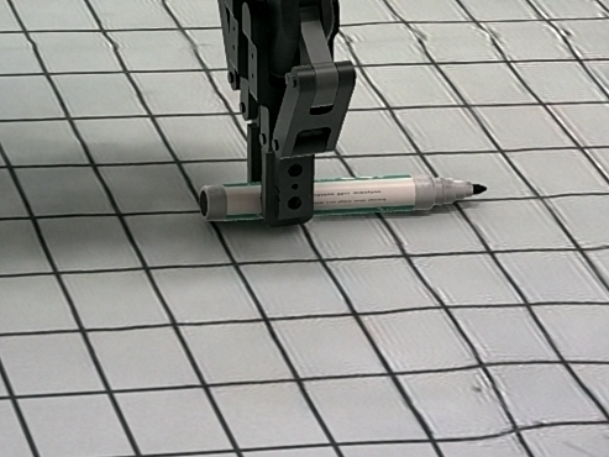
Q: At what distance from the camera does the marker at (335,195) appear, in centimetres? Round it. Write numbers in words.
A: one hundred thirty-five centimetres
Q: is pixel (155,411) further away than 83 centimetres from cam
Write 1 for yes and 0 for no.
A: 1
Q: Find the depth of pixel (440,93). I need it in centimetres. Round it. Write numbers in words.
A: one hundred forty-nine centimetres
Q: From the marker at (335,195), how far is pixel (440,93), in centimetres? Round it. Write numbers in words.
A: fifteen centimetres
